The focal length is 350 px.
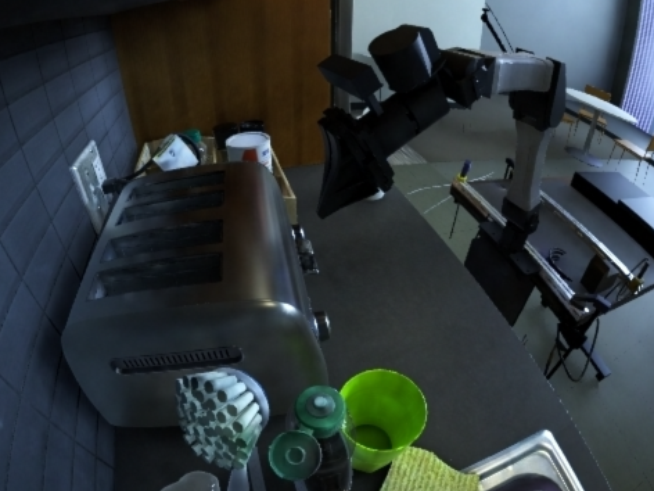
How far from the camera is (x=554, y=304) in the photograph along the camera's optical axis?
0.670 m

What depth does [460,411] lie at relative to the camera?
1.318ft

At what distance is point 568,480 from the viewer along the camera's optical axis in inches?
11.86

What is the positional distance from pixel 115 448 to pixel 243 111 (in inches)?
28.97

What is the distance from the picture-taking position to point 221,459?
175 mm

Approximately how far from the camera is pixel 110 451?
321mm

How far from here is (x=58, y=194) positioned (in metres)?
0.340

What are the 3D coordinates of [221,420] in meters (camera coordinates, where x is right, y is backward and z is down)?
(-0.054, -0.162, 0.090)

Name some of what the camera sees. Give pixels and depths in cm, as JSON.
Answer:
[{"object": "socket", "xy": [92, 194], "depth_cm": 43.2}, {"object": "white dish brush", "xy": [226, 426], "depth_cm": 16.0}]

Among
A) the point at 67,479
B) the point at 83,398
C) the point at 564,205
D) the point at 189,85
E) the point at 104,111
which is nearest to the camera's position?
the point at 67,479

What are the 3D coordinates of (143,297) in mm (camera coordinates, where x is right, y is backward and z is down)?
(-154, -267, 42)

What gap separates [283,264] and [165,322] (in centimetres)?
12.1

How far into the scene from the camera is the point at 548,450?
341mm

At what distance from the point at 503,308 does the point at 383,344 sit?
504mm

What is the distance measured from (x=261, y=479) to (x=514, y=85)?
0.612m

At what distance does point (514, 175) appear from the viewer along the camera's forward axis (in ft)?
2.115

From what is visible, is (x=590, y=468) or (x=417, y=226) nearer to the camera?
(x=590, y=468)

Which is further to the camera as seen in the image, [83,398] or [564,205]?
[564,205]
